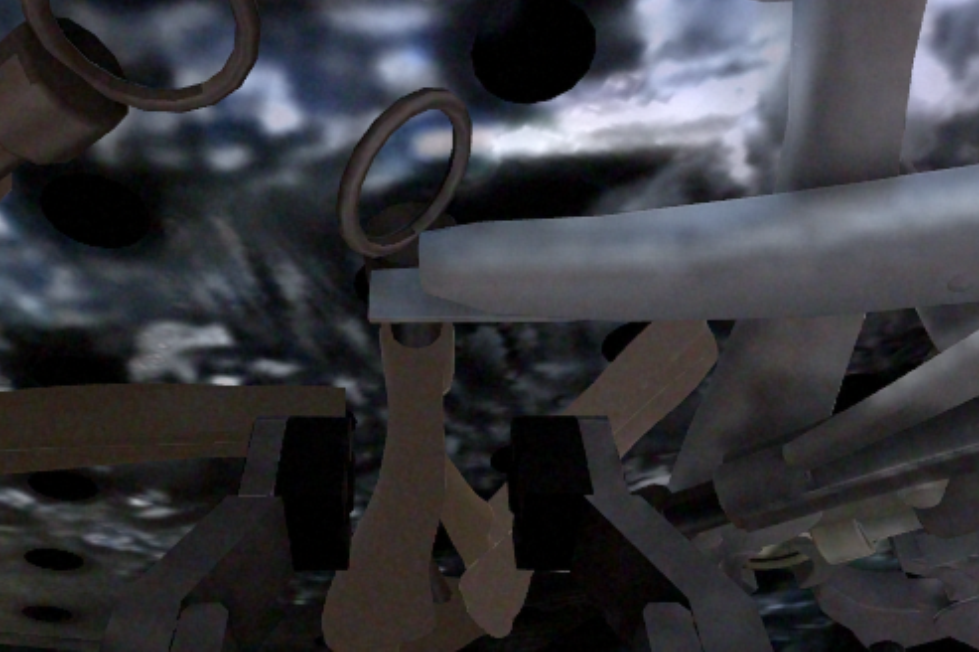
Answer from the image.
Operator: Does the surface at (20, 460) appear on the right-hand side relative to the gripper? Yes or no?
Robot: No.
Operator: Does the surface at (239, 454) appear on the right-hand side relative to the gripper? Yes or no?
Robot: No.
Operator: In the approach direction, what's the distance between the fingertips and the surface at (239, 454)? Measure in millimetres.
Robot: Close to 15 mm.
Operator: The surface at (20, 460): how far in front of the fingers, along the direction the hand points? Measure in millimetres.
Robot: Still 13 mm.
